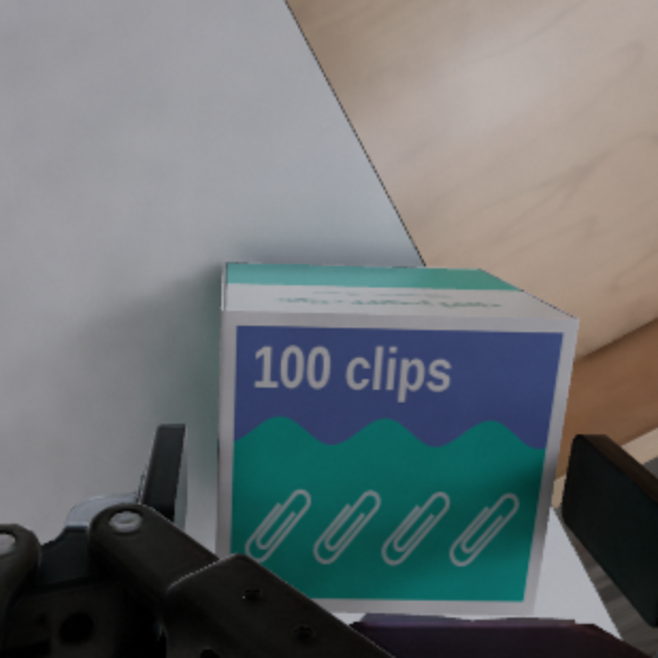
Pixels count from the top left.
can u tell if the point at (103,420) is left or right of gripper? left
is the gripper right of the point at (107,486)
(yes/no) yes
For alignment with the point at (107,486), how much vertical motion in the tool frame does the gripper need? down: 33 millimetres
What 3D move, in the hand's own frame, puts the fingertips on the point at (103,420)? left: 72 millimetres, then down: 11 millimetres, then forward: 37 millimetres
